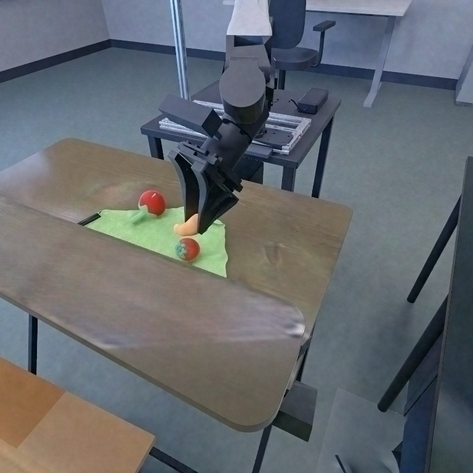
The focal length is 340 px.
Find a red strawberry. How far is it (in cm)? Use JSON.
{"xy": [190, 250], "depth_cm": 56.1}
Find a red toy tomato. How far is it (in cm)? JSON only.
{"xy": [151, 201], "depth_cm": 64.6}
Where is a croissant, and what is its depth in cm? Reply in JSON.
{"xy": [192, 222], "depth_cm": 52.3}
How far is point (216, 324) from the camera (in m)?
0.343
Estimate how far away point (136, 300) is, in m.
0.368
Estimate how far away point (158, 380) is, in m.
0.300
